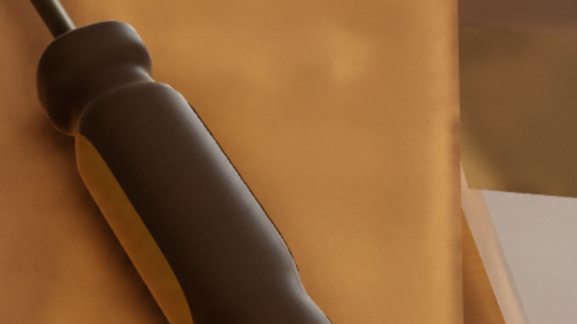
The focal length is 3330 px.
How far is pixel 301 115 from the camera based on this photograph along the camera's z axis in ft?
1.83

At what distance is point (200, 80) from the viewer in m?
0.56

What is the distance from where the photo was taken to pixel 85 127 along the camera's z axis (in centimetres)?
53.1

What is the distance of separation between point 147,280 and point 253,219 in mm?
20

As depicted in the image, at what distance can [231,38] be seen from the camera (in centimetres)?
57.1

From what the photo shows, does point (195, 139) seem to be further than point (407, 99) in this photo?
No

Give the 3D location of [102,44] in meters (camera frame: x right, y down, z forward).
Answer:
(-0.030, -0.019, 0.540)

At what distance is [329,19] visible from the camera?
576mm

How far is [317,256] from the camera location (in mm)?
535

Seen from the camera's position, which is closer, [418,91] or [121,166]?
[121,166]

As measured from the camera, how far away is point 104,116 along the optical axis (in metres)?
0.53

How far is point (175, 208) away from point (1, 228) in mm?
37

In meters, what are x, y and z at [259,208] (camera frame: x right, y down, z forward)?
(-0.005, 0.007, 0.517)

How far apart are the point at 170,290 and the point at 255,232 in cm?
1.6

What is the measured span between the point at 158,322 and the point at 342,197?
0.04 metres

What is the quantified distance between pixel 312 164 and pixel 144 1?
49 mm

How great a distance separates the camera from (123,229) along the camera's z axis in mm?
522

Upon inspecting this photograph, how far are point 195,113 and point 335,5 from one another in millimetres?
54

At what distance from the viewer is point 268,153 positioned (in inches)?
21.72

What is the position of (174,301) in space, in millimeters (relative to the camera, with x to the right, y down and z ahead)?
(-17, 21, 510)
